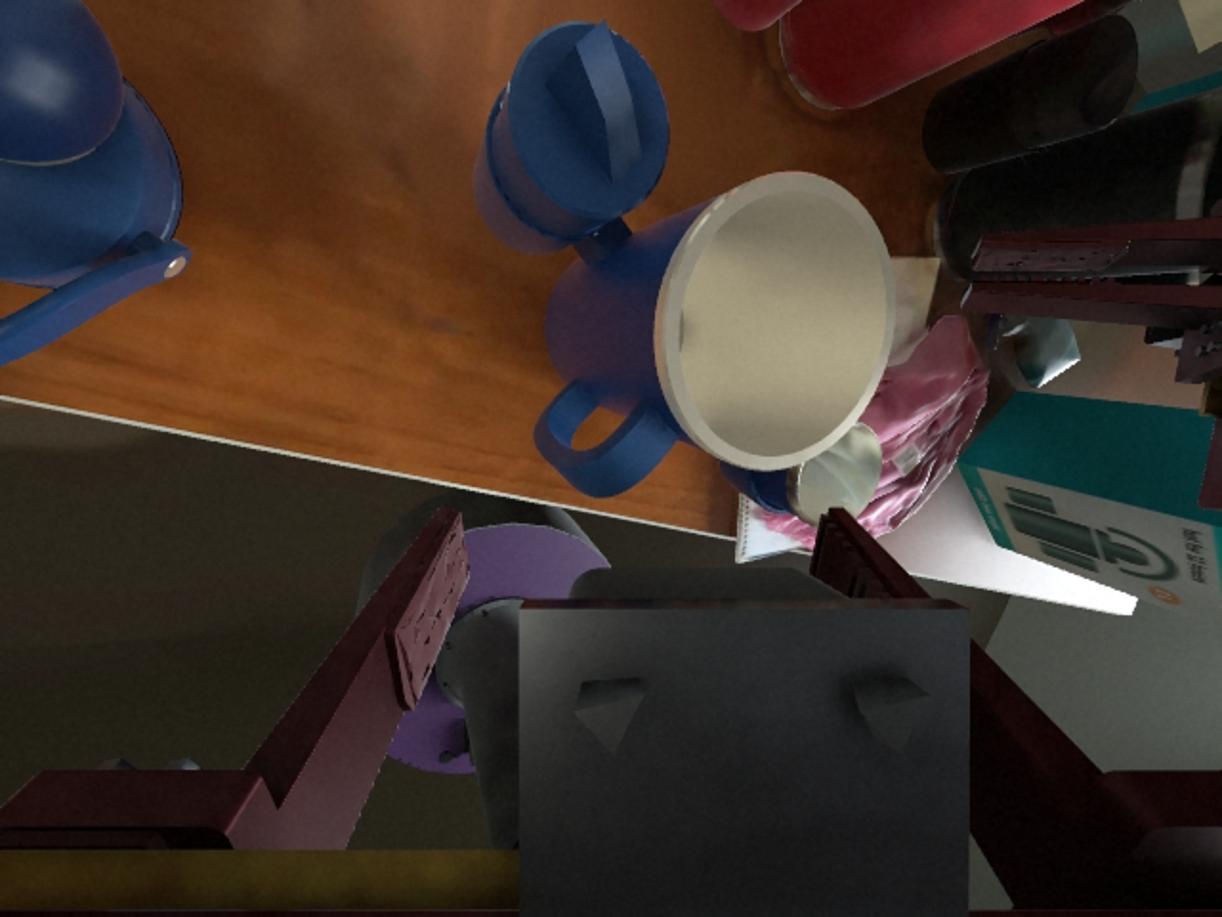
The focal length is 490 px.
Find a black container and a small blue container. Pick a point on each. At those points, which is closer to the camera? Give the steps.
Black container: at (1062, 104), depth: about 34.3 cm
Small blue container: at (604, 104), depth: about 18.3 cm
Comparison: 18.3 < 34.3
Answer: small blue container
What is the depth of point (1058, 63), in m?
0.34
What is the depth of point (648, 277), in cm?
21.0
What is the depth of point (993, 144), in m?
0.39
